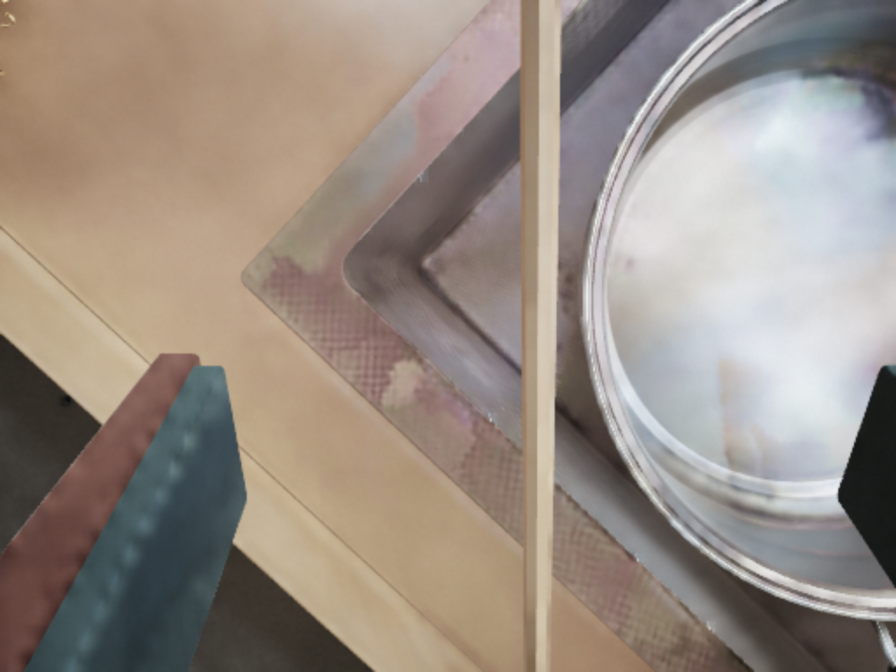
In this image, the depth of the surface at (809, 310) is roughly 18 inches.
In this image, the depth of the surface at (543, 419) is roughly 5 inches.
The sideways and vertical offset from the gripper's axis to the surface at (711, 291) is 6 inches right and 6 inches down.
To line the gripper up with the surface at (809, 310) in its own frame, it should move 8 inches right and 6 inches down.
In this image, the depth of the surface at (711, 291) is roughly 18 inches.
